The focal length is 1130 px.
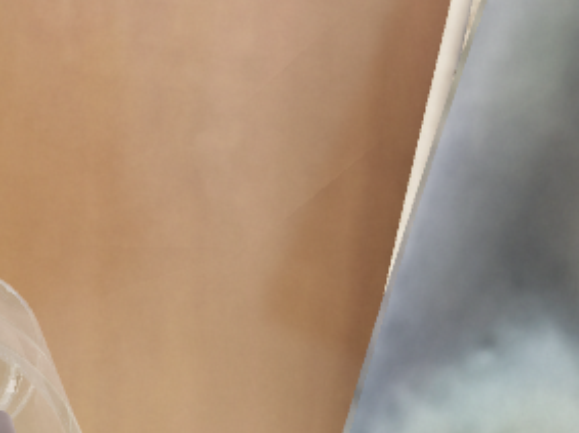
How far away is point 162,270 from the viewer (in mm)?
218

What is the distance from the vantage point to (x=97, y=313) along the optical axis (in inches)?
8.55

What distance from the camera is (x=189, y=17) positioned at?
208mm

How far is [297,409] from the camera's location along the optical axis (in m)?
0.229

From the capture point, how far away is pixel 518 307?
0.203 m

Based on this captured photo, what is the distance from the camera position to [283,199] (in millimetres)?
219

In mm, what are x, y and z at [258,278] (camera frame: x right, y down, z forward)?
(-6, 12, 221)

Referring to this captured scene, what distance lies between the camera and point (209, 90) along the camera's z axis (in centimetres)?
21.2

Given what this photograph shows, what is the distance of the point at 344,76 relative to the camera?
8.49 inches

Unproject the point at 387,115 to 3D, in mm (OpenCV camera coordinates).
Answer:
(18, -19, 219)

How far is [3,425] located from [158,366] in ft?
0.380

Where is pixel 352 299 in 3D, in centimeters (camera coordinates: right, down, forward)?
(1.2, 1.6, 22.6)

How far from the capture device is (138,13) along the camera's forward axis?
0.676 ft
